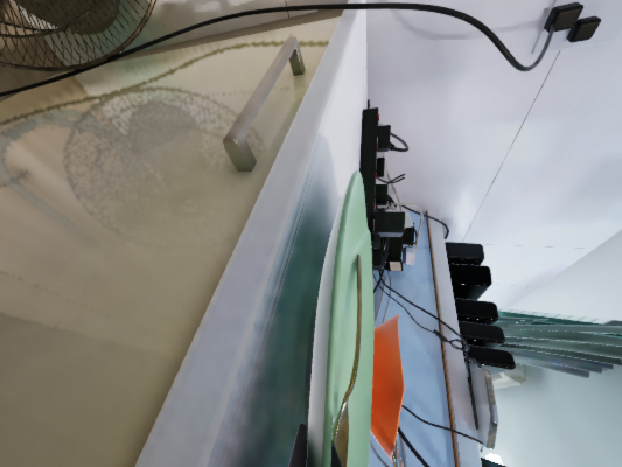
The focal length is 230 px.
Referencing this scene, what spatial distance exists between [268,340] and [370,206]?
0.39 m

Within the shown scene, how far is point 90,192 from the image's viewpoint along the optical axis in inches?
7.45

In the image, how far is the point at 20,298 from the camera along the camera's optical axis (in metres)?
0.13

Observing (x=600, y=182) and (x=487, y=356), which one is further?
(x=600, y=182)

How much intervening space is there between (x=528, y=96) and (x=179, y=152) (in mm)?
729

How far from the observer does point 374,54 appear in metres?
0.54

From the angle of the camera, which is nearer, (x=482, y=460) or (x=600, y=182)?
(x=482, y=460)

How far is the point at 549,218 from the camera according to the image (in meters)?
0.80

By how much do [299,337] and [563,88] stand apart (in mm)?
764

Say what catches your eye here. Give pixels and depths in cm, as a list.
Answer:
- black power strip [370, 133]: 46.0 cm
- flat rectangular box [487, 420]: 45.0 cm
- spoon [343, 437]: 13.8 cm

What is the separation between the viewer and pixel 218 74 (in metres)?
0.33

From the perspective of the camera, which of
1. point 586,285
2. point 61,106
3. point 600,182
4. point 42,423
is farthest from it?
point 586,285

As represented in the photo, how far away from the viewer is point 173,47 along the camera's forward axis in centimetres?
56.0

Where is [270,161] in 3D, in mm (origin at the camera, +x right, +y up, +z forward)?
(-31, 52, 174)

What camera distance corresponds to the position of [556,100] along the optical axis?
1.815 ft

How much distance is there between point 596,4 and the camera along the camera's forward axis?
1.419 feet

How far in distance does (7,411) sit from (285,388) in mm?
117

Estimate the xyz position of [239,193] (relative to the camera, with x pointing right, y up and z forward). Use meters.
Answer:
(-0.049, 0.026, 0.156)
